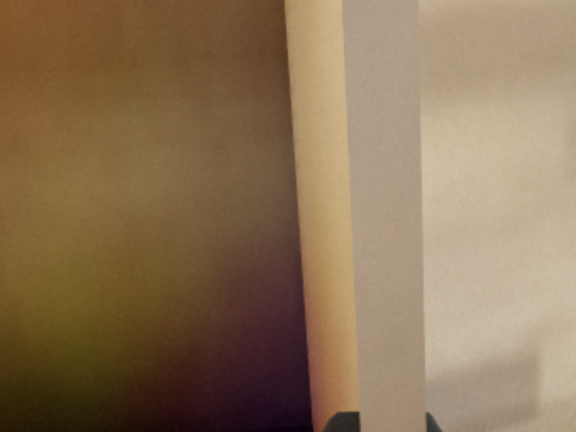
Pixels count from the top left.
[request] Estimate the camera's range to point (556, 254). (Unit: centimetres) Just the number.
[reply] 80.2
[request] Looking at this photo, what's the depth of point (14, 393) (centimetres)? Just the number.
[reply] 61.0
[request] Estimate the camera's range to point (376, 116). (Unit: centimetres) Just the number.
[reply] 5.8
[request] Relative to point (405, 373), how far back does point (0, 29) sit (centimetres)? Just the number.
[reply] 46.3
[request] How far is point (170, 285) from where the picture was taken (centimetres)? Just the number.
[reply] 58.9
